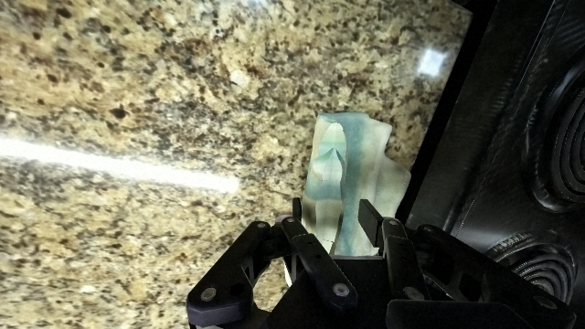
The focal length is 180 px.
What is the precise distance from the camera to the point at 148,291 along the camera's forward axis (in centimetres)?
20.0

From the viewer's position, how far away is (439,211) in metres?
0.187

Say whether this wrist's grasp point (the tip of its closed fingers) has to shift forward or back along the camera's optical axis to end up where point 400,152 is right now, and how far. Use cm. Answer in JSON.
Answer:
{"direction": "forward", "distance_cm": 4.5}

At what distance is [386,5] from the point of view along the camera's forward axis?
0.172 m

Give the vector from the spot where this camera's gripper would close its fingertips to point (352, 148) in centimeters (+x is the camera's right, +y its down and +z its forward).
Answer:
(3.0, -5.5, 2.5)

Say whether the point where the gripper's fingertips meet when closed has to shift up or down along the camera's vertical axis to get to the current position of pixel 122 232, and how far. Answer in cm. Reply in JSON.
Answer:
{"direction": "down", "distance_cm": 2.9}

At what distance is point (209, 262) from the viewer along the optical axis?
8.05 inches

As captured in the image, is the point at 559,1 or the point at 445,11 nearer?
the point at 559,1

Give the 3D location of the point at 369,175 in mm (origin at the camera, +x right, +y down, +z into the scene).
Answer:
(85, 12, 204)

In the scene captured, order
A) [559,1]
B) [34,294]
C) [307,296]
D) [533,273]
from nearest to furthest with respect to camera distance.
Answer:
[307,296] → [559,1] → [34,294] → [533,273]

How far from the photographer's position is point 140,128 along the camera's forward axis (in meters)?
0.161

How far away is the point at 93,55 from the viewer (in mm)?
143

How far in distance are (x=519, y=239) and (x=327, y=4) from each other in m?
0.321

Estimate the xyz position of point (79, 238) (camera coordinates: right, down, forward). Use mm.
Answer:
(-202, 70, 174)

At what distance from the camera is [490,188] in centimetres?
18.8

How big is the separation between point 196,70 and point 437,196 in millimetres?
261

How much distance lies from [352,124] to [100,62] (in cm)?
22.0

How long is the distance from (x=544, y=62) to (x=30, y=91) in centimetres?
42.6

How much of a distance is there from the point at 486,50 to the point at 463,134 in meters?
0.082

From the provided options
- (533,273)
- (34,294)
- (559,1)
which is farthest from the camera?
(533,273)

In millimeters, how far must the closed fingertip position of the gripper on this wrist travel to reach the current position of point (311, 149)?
61

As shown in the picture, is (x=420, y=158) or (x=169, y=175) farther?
(x=420, y=158)

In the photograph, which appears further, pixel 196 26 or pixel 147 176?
pixel 147 176

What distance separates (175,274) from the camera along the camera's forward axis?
0.658 ft

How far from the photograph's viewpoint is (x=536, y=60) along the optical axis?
5.91 inches

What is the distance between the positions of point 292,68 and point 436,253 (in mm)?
179

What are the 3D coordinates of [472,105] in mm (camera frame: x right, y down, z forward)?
(173, -57, 178)
